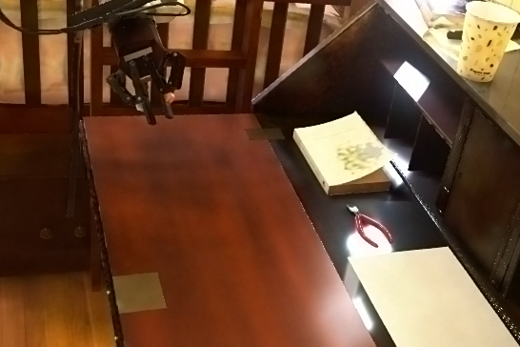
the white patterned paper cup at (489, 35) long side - 0.13 m
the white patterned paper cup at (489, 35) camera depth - 1.20 m
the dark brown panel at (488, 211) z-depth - 1.22 m
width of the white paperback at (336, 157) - 0.14 m
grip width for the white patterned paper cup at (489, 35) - 0.07 m
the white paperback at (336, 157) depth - 1.41 m
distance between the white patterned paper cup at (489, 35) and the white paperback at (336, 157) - 0.37 m
